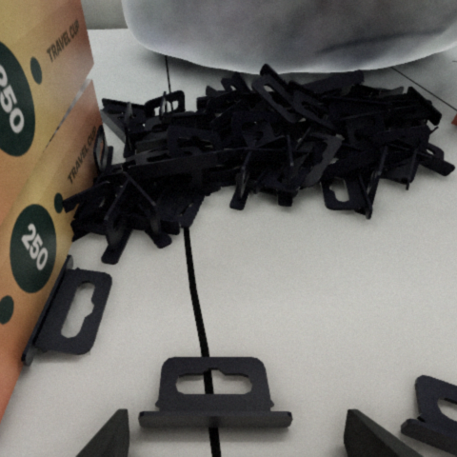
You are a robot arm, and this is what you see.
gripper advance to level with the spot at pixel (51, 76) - 0.08 m.
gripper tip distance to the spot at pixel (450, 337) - 0.10 m.
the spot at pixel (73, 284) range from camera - 0.15 m.
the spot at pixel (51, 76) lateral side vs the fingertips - Left.
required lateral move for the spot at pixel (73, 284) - Left.
